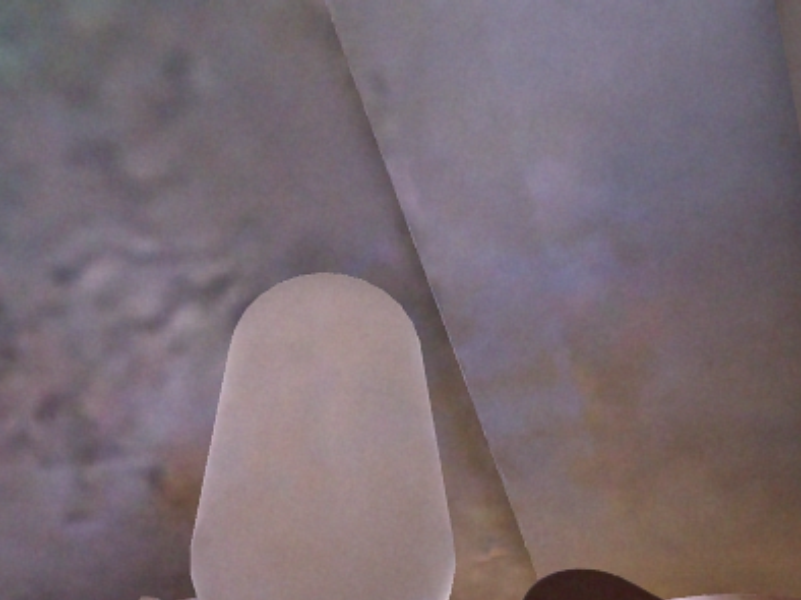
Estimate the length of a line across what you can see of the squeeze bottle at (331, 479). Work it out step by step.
Real size: about 3.4 cm
Edges: (203, 477), (443, 481)
Apparent size = sqrt((443 - 203)^2 + (481 - 477)^2) = 240 px
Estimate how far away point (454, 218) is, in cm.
16.0
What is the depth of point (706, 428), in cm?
18.4
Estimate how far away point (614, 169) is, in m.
0.156
